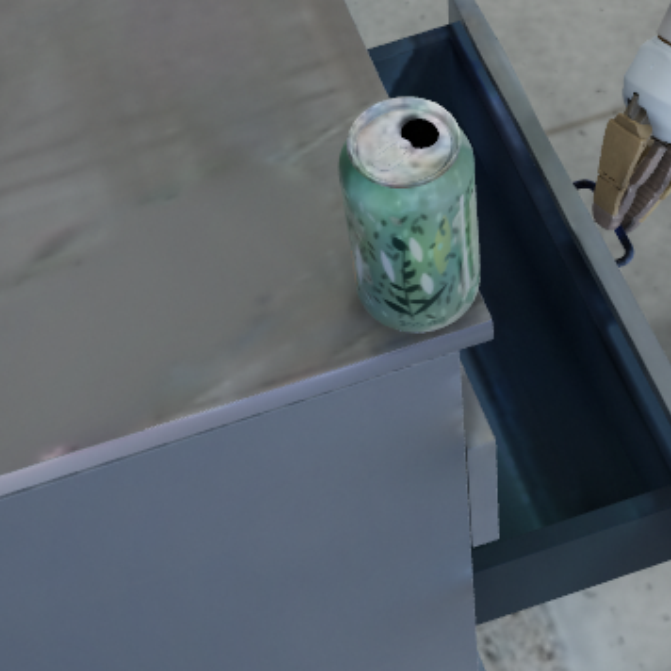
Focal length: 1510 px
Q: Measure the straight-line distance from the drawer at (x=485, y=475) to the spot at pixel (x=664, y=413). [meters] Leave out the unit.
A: 0.32
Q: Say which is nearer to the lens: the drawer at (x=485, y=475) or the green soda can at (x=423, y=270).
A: green soda can
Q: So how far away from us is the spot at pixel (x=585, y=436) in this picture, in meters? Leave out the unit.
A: 1.31
